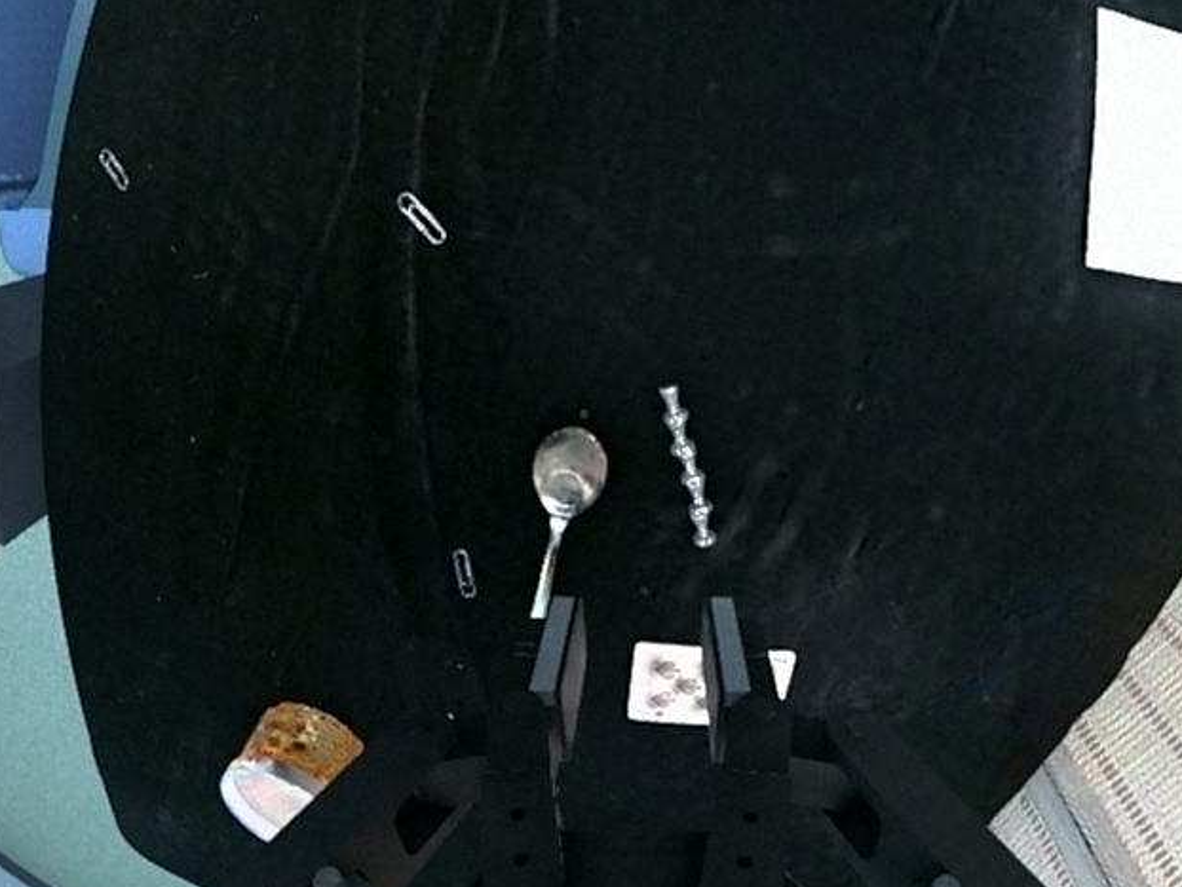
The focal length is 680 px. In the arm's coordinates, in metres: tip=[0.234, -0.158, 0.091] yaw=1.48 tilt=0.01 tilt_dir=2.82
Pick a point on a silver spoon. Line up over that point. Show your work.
Silver spoon: pixel (557, 466)
Spot straight below the gripper: (648, 429)
Offset right in the image ≈ -0.041 m
Offset up in the image ≈ -0.016 m
Image right, in the arm's axes = (cos(yaw), sin(yaw)) = (cos(1.48), sin(1.48)) = (0.091, 0.996)
Image up, in the arm's axes = (-sin(yaw), cos(yaw)) = (-0.996, 0.091)
Move = offset right × image right + offset up × image up = -0.041 × (0.091, 0.996) + (-0.016) × (-0.996, 0.091) = (0.012, -0.042) m
New position = tip + move = (0.234, -0.158) + (0.012, -0.042) = (0.246, -0.200) m
Length of the move = √(0.012² + (-0.042)²) = 0.044 m
Already lined up (within 0.02 m)? 0.044 ≥ 0.02, so no
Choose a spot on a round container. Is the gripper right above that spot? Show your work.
Round container: pixel (327, 754)
Spot straight below the gripper: (648, 429)
Offset right in the image ≈ -0.195 m
Offset up in the image ≈ -0.197 m
Image right, in the arm's axes = (cos(yaw), sin(yaw)) = (cos(1.48), sin(1.48)) = (0.091, 0.996)
Image up, in the arm's axes = (-sin(yaw), cos(yaw)) = (-0.996, 0.091)
Move = offset right × image right + offset up × image up = -0.195 × (0.091, 0.996) + (-0.197) × (-0.996, 0.091) = (0.178, -0.212) m
New position = tip + move = (0.234, -0.158) + (0.178, -0.212) = (0.412, -0.370) m
Length of the move = √(0.178² + (-0.212)²) = 0.277 m
Lined up (within 0.02 m)? 0.277 ≥ 0.02, so no
